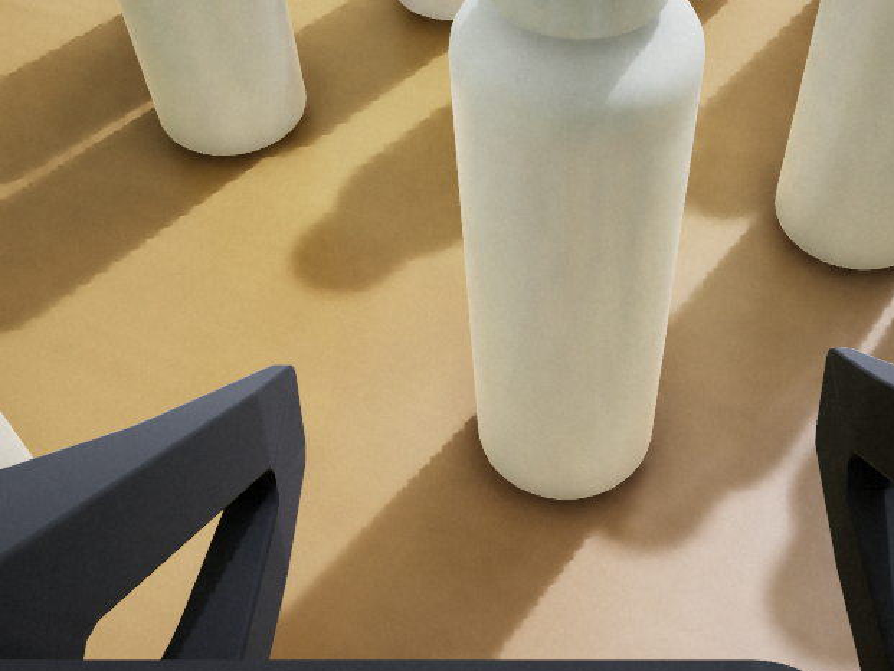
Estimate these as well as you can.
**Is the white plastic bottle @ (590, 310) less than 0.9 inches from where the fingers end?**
no

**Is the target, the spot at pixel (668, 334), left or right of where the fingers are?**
right

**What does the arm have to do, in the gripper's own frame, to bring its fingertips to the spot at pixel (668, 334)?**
right by 1.0 inches / down by 1.9 inches / forward by 4.0 inches

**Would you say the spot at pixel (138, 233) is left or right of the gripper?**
left

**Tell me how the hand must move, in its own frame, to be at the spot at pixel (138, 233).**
left by 4.0 inches / down by 1.4 inches / forward by 5.1 inches

